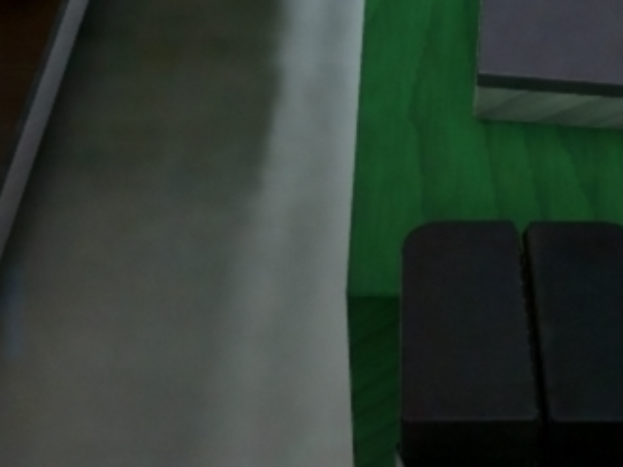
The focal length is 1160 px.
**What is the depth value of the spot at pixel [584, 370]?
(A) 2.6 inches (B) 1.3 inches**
A

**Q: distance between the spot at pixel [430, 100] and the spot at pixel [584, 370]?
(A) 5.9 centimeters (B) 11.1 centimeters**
A

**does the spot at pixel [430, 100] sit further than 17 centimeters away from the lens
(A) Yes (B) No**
B

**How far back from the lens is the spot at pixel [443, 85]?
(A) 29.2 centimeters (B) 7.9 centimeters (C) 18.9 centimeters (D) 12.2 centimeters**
D

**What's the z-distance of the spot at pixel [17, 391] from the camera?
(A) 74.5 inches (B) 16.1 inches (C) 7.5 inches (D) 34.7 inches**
C

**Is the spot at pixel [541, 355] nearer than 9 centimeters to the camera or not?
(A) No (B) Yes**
B

